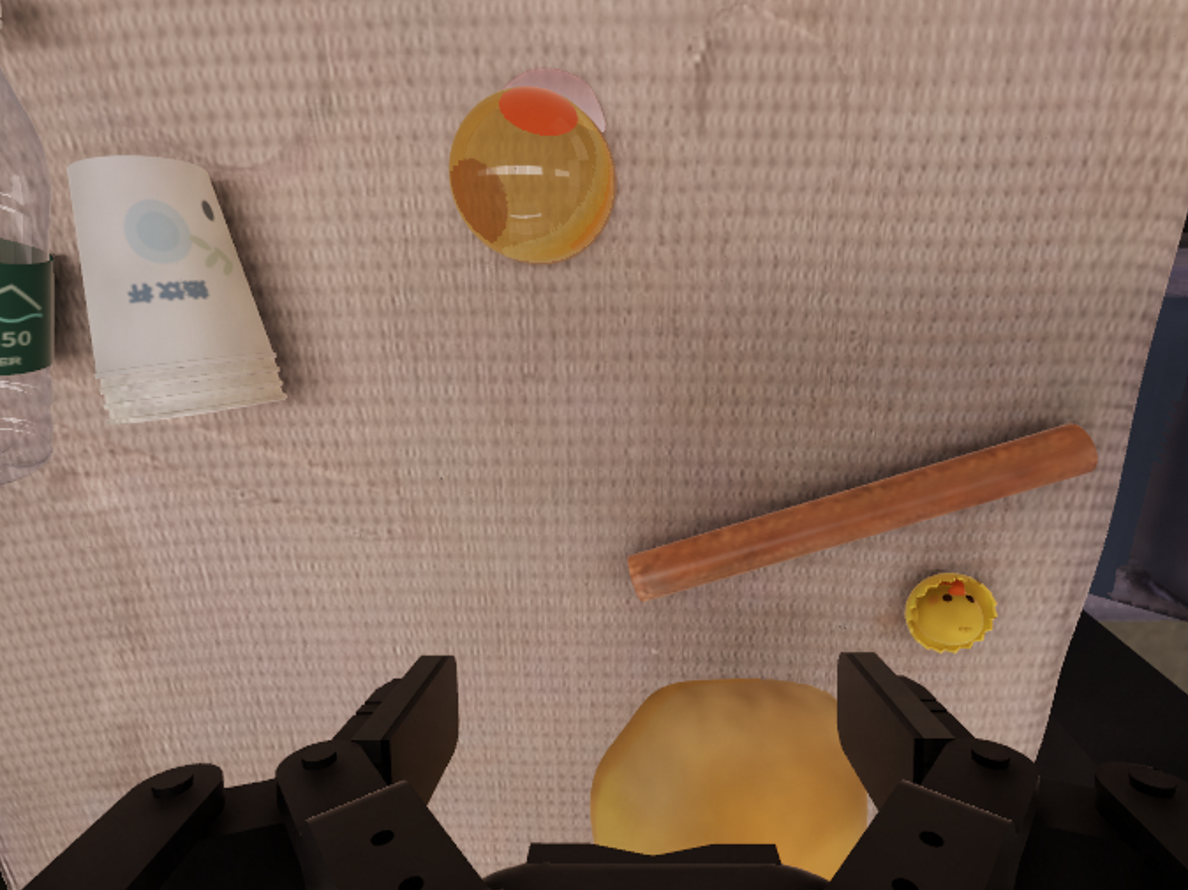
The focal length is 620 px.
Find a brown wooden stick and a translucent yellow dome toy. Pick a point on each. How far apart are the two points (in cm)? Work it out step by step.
Brown wooden stick: pixel (1049, 459), depth ≈ 29.9 cm
Translucent yellow dome toy: pixel (570, 127), depth ≈ 23.9 cm
Offset in the image plane ≈ 26.3 cm
Depth offset = 29.9 − 23.9 = 6.0 cm
Distance = √(offset in the image plane² + depth offset²) = √(26.3² + 6.0²) = 27.0 cm
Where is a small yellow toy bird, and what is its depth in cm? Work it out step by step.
Location: (950, 621)
Edges: (925, 634), (971, 597)
Apparent span = √((971 − 925)² + (634 − 597)²) = 59 px
Actual span ≈ 3.1 cm
Depth = focal length × actual span ÷ apparent span = 620 × 3.1 ÷ 59 = 32.6 cm
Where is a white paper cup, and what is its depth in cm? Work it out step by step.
Location: (193, 291)
Edges: (157, 156), (185, 366)
Apparent span = √((185 − 157)² + (366 − 156)²) = 212 px
Actual span ≈ 8.7 cm
Depth = focal length × actual span ÷ apparent span = 620 × 8.7 ÷ 212 = 25.4 cm
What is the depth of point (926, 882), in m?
0.062
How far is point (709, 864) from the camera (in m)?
0.074
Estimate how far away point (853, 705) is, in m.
0.126
